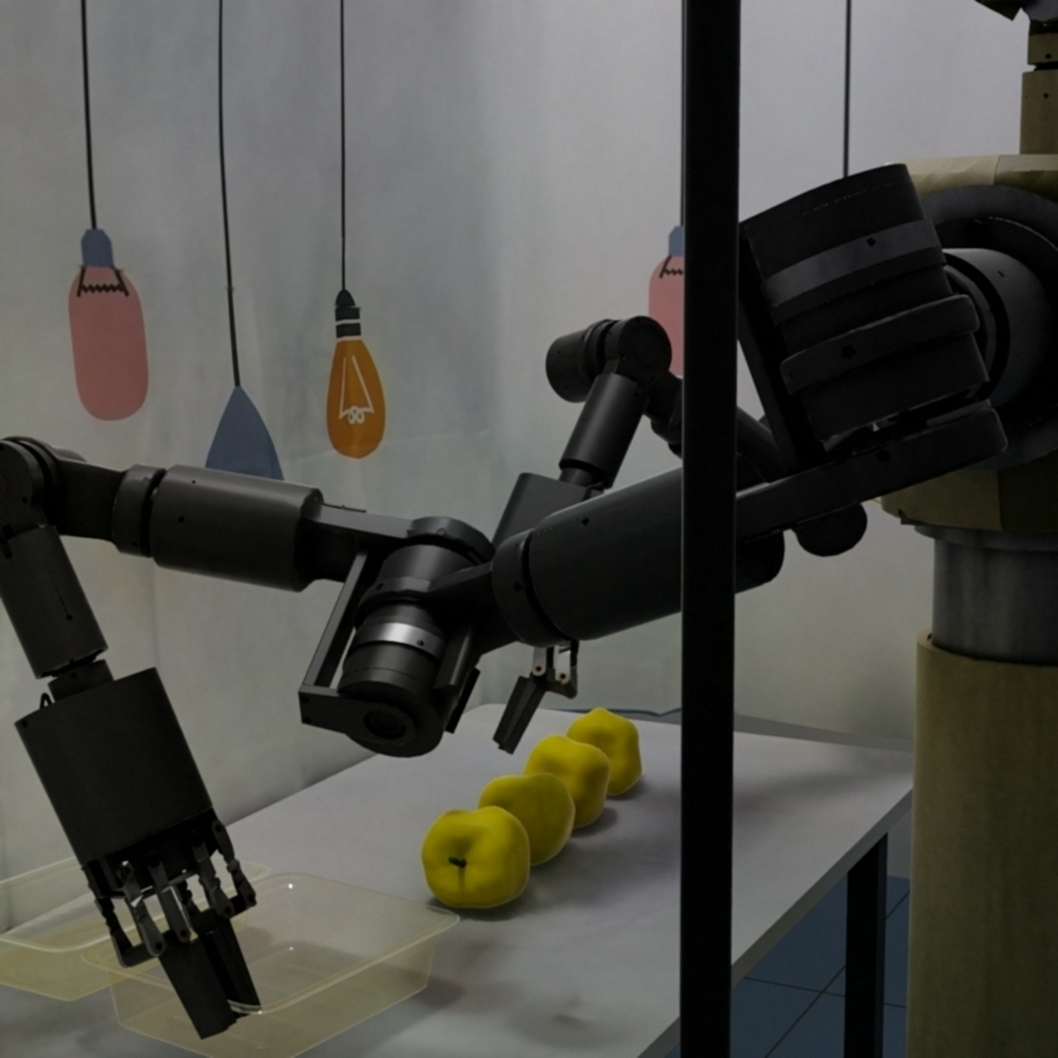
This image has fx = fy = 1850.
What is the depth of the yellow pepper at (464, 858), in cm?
141.8
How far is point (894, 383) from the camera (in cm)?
86.1
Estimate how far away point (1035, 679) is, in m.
1.208
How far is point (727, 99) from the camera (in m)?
0.714
